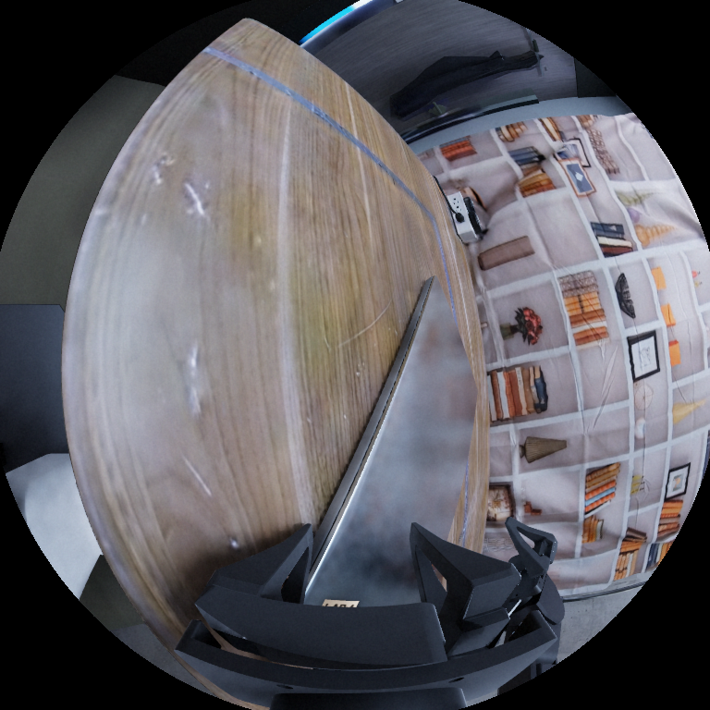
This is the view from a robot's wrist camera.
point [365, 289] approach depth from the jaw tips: 3.6in.
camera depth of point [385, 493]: 6.2in.
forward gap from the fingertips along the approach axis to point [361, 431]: 2.4in.
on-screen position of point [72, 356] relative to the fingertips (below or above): Above.
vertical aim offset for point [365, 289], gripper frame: Up by 6.1in.
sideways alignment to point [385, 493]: Right by 0.7in.
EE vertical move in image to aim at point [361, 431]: Up.
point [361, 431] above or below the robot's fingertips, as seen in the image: Above.
